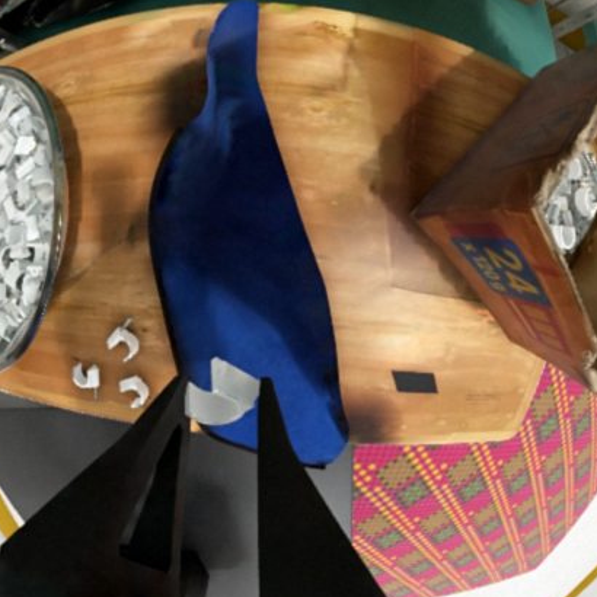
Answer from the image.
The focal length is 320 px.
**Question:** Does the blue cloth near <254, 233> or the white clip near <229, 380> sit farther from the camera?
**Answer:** blue cloth

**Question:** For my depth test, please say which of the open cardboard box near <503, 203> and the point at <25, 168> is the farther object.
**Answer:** point at <25, 168>

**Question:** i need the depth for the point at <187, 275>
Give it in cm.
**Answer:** 20.5

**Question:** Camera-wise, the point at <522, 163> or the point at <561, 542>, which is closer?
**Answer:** point at <522, 163>

